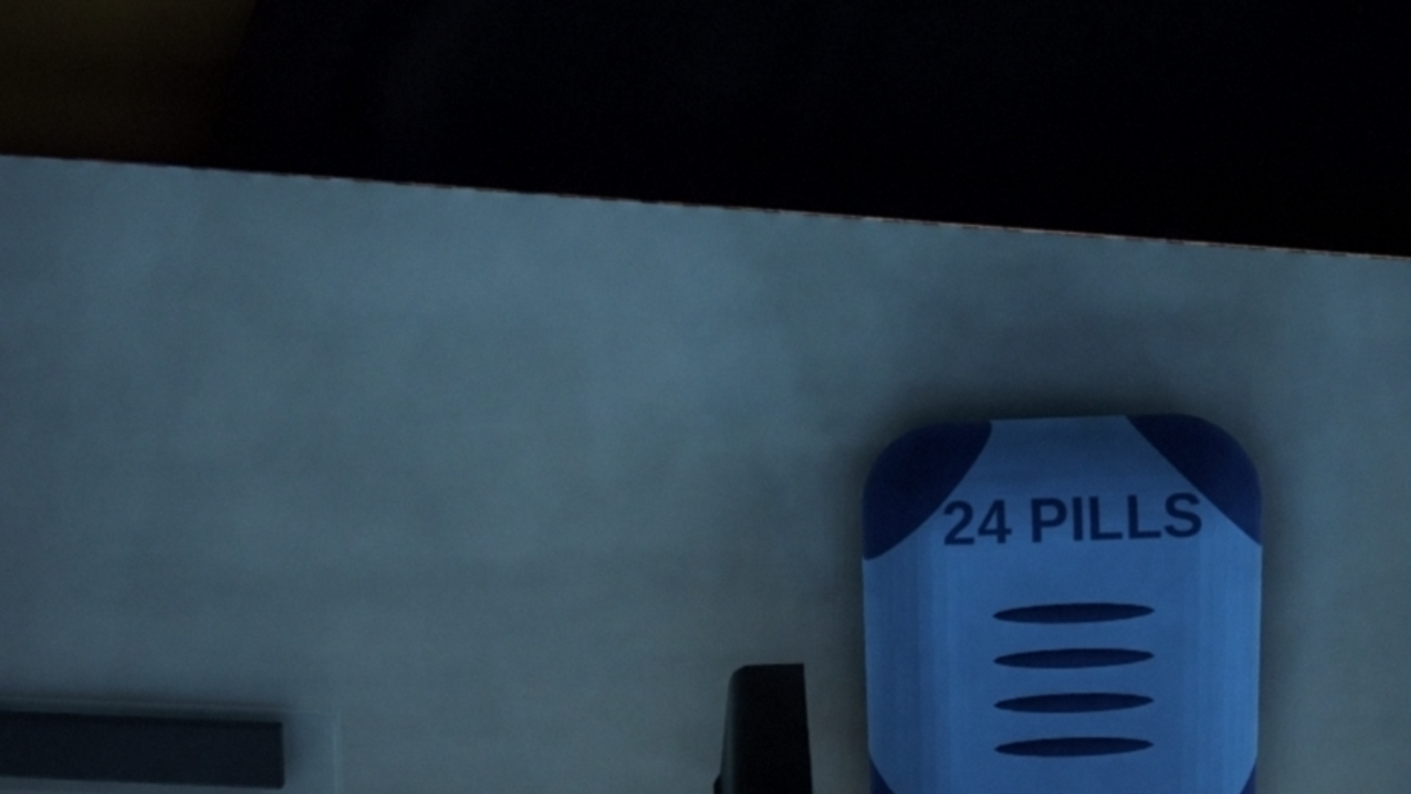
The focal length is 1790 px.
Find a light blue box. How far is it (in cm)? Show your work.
Location: (1052, 549)
Opposite edges: (865, 649), (1259, 637)
Size in the image = √((1259 - 865)² + (649 - 637)²) = 394 px
Actual size ≈ 4.2 cm
Distance from the camera = focal length × actual size / size in the image = 1790 × 4.2 / 394 = 19.1 cm
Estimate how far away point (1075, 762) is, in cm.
19.1
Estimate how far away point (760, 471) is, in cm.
20.6
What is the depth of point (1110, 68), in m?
0.20
